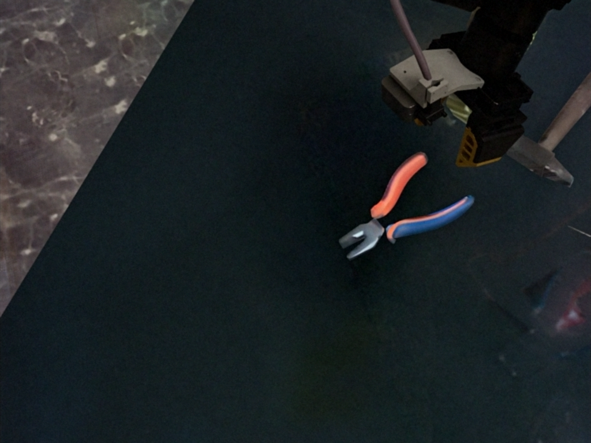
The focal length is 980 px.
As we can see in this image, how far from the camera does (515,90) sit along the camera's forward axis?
2.977 feet

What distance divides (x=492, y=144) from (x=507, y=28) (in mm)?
112

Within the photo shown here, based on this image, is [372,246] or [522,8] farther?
[372,246]

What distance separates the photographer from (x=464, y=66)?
35.20 inches

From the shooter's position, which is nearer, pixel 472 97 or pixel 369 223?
pixel 472 97

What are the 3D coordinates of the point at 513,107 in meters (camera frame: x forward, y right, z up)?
(0.895, 0.199, 0.105)

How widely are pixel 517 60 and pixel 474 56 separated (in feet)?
0.130

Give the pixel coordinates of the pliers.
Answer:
(401,174)

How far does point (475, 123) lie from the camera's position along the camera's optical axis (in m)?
0.893

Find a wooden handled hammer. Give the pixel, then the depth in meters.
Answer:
(581, 102), 1.108 meters

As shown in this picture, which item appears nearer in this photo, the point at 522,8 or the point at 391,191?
the point at 522,8

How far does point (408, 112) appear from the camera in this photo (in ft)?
2.867

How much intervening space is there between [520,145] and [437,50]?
0.237 meters

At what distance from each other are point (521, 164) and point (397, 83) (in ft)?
0.920

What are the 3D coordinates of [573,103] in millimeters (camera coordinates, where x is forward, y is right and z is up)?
(1108, 315, 134)

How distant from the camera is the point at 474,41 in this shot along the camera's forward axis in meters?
0.881

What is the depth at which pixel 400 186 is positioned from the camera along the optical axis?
1100 mm

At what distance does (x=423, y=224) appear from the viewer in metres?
1.073

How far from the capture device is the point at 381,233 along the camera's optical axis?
1082mm
